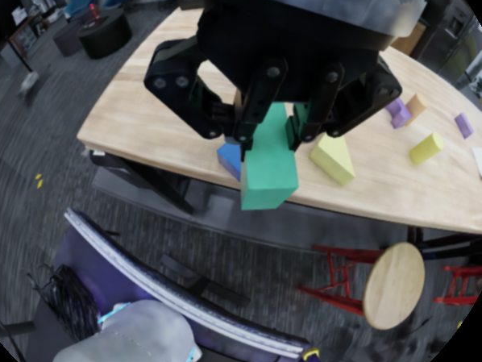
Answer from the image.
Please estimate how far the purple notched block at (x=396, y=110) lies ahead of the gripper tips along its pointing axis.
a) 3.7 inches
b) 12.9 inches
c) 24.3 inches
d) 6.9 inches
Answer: a
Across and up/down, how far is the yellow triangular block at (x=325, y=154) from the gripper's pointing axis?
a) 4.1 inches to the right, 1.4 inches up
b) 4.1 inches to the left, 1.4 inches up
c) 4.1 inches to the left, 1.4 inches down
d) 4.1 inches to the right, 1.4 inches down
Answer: a
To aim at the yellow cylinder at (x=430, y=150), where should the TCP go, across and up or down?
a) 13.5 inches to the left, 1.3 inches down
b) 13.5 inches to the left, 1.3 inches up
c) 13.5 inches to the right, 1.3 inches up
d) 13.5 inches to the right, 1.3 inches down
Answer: c
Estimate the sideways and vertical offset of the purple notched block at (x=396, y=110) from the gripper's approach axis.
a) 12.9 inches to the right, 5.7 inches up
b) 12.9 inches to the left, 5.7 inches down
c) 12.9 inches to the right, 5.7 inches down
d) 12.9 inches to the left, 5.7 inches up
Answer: a
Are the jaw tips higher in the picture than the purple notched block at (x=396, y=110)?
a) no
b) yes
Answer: a
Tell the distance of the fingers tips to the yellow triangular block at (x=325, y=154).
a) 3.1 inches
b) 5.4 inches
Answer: b
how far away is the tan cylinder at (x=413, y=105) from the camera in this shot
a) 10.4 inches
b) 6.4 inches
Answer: a
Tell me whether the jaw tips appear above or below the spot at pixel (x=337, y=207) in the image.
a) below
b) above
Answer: b
